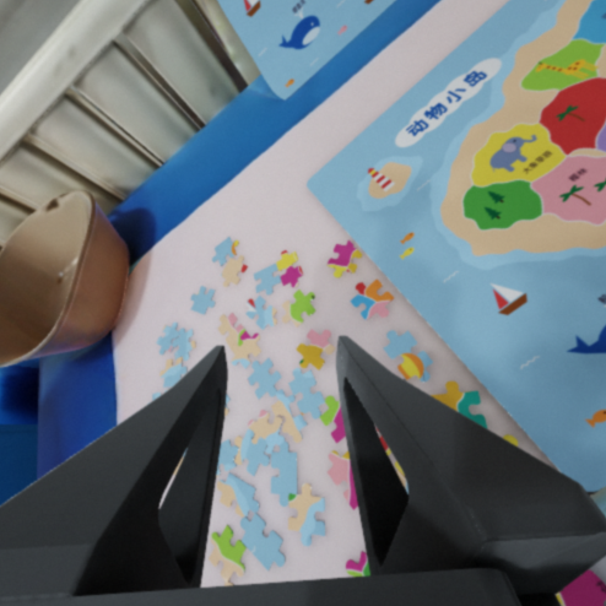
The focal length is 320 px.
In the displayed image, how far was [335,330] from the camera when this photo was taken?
255mm

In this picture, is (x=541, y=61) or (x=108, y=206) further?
(x=108, y=206)

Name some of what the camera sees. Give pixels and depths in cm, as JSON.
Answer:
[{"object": "brown basin", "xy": [63, 261], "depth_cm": 47.6}]

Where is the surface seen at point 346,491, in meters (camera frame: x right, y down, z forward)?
(0.029, 0.124, 0.213)

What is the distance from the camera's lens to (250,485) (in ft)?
0.807

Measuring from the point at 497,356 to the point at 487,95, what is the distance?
208 millimetres

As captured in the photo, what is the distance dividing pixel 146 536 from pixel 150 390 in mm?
308

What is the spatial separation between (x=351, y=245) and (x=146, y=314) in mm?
249

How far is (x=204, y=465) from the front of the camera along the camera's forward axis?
0.093 meters

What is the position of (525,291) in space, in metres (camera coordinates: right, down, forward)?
(0.138, -0.007, 0.201)

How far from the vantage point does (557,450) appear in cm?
17.1

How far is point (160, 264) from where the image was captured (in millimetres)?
388

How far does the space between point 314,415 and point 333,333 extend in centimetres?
6.4

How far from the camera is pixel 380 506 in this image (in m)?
0.087

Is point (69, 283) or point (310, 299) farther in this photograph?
point (69, 283)

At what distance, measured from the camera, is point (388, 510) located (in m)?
0.086

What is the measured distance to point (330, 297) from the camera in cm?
26.7

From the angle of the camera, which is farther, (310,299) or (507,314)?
(310,299)
